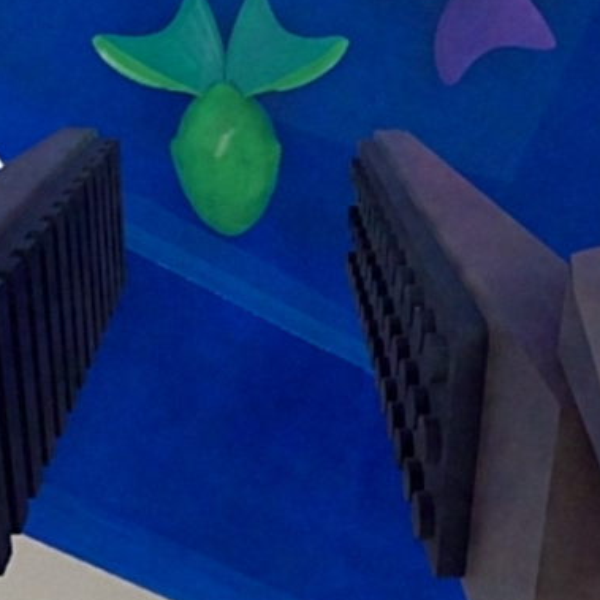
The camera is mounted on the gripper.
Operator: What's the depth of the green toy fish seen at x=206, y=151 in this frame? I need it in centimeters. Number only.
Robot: 12.2
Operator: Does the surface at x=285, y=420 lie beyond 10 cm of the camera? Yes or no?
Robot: yes
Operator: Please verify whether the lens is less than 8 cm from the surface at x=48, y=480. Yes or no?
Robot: no
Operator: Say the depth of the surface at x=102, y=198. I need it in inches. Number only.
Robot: 3.5
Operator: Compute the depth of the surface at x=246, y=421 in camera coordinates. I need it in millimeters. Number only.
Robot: 126
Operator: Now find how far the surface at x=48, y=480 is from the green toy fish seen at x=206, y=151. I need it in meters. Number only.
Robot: 0.052
